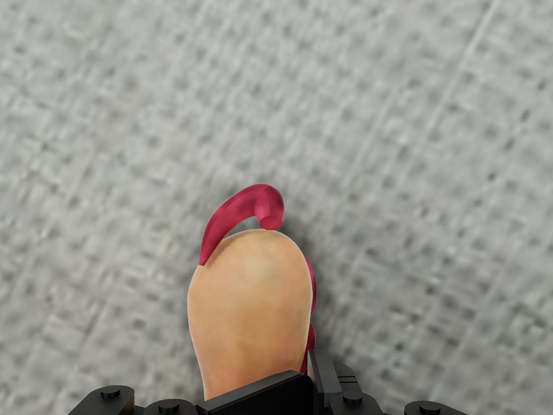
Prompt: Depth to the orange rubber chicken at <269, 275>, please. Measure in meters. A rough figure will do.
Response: 0.14

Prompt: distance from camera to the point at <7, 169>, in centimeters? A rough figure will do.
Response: 17

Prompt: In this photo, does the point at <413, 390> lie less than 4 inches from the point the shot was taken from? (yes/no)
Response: no

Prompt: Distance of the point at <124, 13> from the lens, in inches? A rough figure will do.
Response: 7

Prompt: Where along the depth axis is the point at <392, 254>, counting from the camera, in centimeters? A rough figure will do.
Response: 17

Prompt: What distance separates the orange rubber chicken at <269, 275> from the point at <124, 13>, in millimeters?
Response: 103

